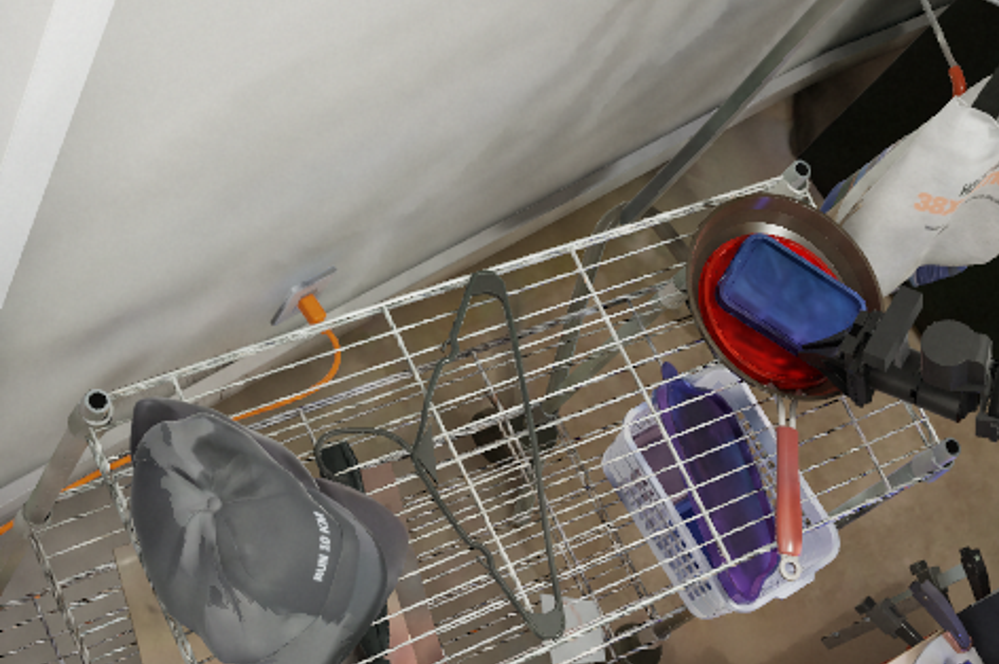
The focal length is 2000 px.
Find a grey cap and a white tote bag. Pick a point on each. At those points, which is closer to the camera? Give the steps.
Grey cap: pixel (269, 544), depth ≈ 179.8 cm
White tote bag: pixel (968, 153), depth ≈ 225.9 cm
Comparison: 179.8 < 225.9
Closer to the camera: grey cap
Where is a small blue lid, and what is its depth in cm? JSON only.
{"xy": [765, 280], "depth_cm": 228.0}
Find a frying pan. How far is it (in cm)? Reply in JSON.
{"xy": [828, 244], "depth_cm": 235.1}
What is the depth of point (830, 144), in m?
3.626
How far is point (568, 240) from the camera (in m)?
3.421
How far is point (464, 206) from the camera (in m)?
3.038
